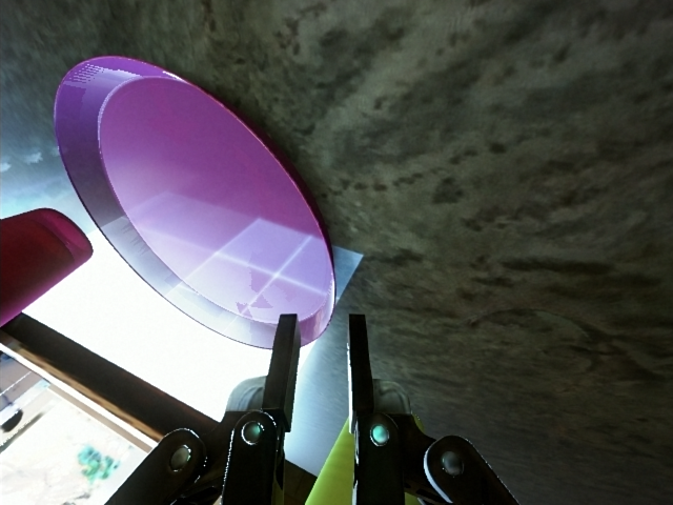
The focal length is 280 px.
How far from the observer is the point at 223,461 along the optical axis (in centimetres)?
7.8

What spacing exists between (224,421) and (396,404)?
54mm

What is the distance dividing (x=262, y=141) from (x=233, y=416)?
94mm

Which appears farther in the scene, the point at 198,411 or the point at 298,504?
the point at 198,411

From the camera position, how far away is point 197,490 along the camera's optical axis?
0.249 ft

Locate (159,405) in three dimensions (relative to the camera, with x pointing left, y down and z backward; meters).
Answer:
(0.330, 0.285, -0.522)

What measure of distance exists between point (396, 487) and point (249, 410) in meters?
0.047

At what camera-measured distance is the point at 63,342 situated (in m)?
0.601

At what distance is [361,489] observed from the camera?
0.069 meters

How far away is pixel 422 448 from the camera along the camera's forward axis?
0.263ft

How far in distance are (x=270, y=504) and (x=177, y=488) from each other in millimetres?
24

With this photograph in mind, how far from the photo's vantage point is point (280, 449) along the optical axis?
88 mm

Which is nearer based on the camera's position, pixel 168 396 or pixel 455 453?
pixel 455 453

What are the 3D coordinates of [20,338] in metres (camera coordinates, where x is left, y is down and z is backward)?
(0.679, 0.184, -0.602)

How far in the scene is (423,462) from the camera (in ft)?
0.255

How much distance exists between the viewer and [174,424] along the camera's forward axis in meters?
0.500

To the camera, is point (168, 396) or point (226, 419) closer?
point (226, 419)

